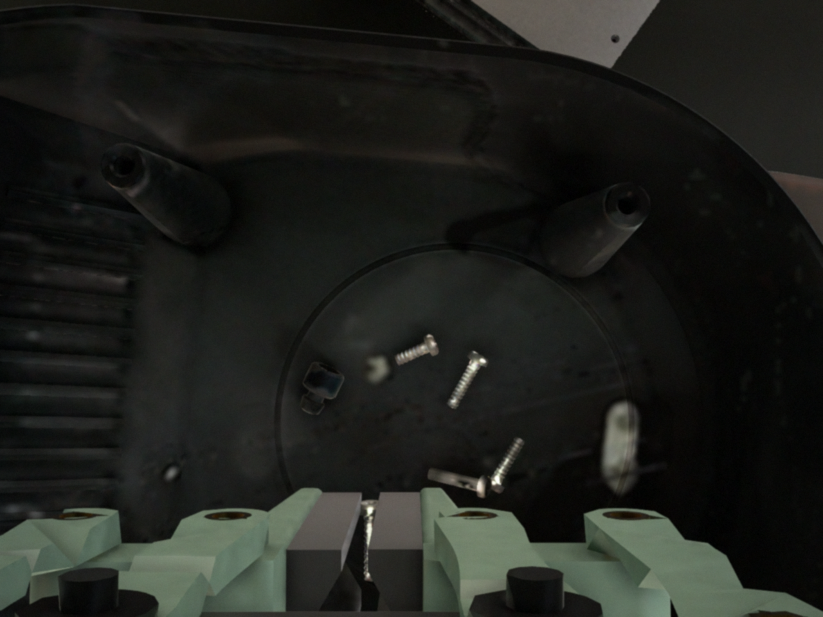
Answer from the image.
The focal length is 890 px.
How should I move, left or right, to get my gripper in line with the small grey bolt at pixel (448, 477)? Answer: right
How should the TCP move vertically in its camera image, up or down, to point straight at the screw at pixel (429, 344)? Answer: up
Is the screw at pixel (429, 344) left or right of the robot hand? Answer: right
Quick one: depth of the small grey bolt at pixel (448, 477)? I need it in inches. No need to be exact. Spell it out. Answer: eight inches
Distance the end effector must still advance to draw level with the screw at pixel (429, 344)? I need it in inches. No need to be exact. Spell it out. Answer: two inches
